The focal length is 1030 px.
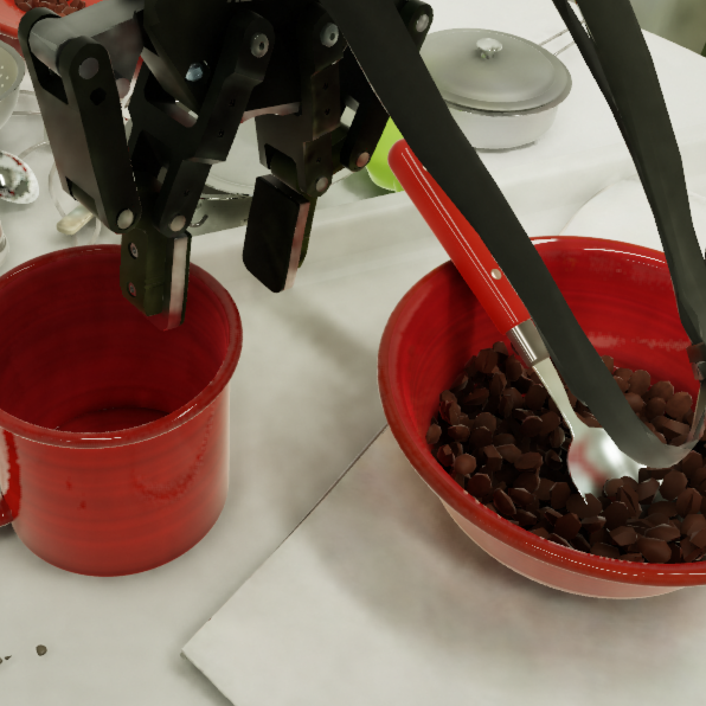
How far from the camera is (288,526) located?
0.377 metres

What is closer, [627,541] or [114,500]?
[114,500]

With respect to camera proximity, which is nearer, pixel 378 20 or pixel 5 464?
pixel 378 20

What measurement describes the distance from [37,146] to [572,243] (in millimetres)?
296

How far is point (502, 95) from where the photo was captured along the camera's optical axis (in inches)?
22.08

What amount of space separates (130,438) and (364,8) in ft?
0.625

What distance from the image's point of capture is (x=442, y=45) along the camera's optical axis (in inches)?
23.36

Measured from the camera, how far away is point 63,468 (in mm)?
313

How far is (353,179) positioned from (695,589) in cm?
28.2

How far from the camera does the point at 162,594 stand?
0.353m

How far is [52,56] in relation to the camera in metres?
0.248

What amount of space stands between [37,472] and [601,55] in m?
0.225

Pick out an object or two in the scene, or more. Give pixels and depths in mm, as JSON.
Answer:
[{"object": "red mug", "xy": [124, 438], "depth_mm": 301}]

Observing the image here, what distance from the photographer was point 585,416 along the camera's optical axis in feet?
1.354

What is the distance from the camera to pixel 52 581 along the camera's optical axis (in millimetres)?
354

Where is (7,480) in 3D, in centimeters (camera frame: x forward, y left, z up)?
(33.6, 11.3, -4.1)

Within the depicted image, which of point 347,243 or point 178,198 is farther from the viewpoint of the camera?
point 347,243

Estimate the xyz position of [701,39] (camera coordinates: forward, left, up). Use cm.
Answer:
(173.3, -59.7, 53.6)
